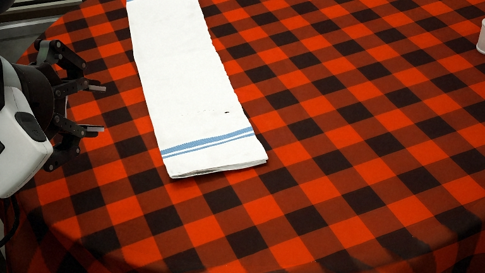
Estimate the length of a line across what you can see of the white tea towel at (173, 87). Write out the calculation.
Physical size ≈ 13.9 cm
Opposite edges: (144, 96), (226, 72)
Size in pixels = √((226 − 144)² + (96 − 72)²) = 85 px
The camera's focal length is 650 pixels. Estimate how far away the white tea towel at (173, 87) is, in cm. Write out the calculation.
Depth = focal length × physical size / size in pixels = 650 × 13.9 / 85 = 106.3 cm
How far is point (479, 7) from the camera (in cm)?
117.1
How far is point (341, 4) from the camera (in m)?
1.223
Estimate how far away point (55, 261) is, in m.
0.900
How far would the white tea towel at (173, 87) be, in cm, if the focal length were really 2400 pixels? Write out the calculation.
Depth = focal length × physical size / size in pixels = 2400 × 13.9 / 85 = 392.5 cm
